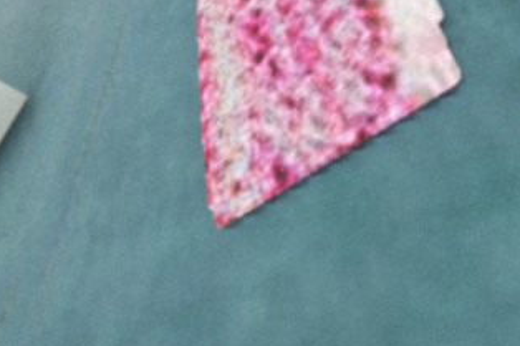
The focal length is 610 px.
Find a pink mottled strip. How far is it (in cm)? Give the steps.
Pixel: (292, 108)
Edges: (205, 158), (441, 13)
Apparent span = √((441 - 205)² + (158 - 13)²) = 277 px
Actual span ≈ 9.0 cm
Distance from the camera = focal length · actual span / apparent span = 610 · 9.0 / 277 = 19.8 cm
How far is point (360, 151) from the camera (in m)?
0.17
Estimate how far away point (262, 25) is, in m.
0.22
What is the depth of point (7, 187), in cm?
29.4
